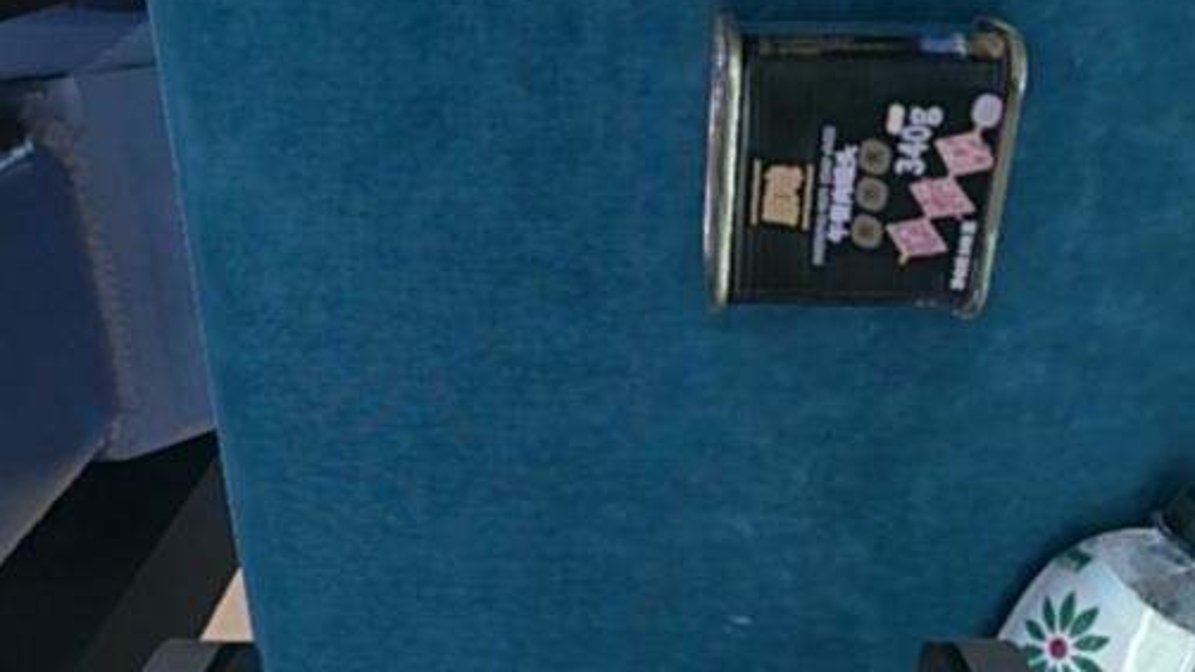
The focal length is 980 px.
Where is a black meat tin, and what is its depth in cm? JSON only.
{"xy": [801, 210], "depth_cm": 31.6}
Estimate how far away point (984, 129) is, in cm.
30.3
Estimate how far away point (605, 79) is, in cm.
34.9
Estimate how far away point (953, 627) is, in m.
0.444
